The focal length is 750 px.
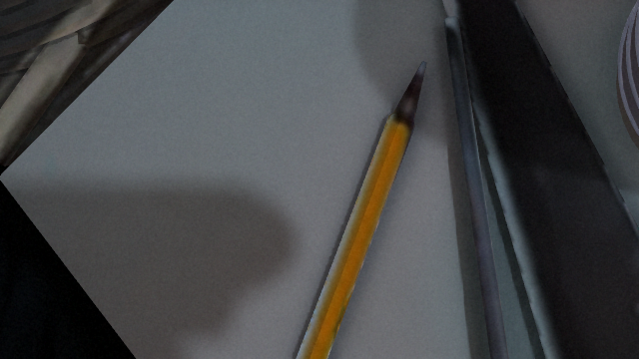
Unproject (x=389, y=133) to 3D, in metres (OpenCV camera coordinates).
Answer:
(0.026, -0.017, 0.275)

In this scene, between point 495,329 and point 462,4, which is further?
point 462,4

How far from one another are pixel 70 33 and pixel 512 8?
0.176 m

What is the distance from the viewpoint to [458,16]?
281 millimetres

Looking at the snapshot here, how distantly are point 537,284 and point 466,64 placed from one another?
84 mm

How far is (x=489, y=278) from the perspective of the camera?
251 millimetres

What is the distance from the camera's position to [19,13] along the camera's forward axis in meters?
0.287

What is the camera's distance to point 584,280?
0.253 m

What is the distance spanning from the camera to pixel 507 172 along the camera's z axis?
0.871ft

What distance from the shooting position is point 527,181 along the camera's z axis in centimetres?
26.3

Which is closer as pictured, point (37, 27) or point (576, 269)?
point (576, 269)

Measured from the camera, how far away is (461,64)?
0.270 metres

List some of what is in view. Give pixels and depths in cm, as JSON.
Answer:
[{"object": "yellow pencil", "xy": [392, 142], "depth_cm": 27.3}]

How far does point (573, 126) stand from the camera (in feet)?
0.865

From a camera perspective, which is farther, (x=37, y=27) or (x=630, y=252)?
(x=37, y=27)

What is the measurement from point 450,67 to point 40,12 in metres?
0.157

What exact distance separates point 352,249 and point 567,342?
3.11 inches

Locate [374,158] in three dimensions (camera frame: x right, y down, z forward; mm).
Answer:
(20, -8, 275)
